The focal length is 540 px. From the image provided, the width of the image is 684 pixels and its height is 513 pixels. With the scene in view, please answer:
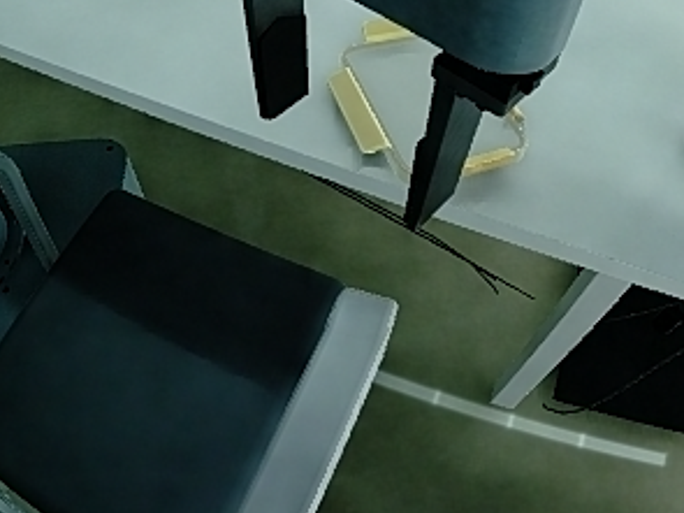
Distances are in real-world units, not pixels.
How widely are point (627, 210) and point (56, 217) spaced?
36.35 inches

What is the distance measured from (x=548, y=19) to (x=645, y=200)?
418 millimetres

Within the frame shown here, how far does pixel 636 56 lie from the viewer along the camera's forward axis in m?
0.585

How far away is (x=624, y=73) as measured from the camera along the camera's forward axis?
0.565 m

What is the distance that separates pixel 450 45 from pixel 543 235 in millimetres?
340

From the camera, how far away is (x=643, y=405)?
1.055m

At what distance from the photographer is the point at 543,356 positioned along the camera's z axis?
2.808 feet

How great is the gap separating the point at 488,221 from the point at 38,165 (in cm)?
92.3

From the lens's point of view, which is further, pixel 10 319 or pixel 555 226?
pixel 10 319

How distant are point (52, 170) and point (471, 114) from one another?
1.015 metres

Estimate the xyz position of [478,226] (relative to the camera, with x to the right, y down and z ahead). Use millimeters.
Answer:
(120, -25, 469)

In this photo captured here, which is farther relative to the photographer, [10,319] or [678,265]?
[10,319]

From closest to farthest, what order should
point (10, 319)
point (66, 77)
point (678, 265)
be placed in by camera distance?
1. point (678, 265)
2. point (66, 77)
3. point (10, 319)

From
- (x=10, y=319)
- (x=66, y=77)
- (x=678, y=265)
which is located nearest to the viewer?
(x=678, y=265)

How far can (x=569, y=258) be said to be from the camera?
0.455m

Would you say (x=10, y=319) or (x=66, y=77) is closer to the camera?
(x=66, y=77)

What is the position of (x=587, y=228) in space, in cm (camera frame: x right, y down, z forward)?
(21.7, -2.0, 44.8)

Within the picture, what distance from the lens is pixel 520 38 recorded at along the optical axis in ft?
0.413

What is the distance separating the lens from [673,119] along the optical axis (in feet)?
1.725

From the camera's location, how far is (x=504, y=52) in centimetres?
13.1

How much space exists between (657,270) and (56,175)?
1018 millimetres

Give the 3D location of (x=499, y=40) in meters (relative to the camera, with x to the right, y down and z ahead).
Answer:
(0.040, -0.055, 0.128)

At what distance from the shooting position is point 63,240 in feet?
2.949
